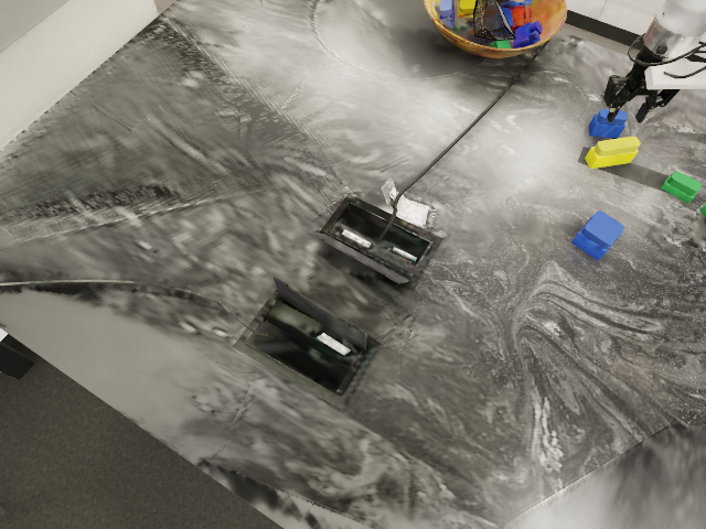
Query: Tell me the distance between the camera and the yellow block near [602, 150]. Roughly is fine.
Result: Roughly 108 cm
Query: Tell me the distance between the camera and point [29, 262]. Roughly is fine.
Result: Roughly 101 cm
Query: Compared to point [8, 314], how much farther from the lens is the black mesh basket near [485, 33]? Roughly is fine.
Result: Roughly 27 cm
